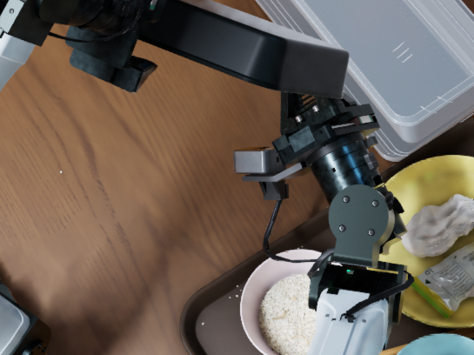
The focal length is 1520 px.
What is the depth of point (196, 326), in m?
1.568
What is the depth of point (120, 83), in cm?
131.3
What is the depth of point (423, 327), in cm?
152.7
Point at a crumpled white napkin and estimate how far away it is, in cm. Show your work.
Position in the image: (424, 234)
Edges: (425, 206), (454, 242)
Apparent size = √((454 − 425)² + (242 − 206)²) = 46 px
Physical size ≈ 4.8 cm
Depth = focal length × physical size ÷ apparent size = 1520 × 4.8 ÷ 46 = 158.6 cm
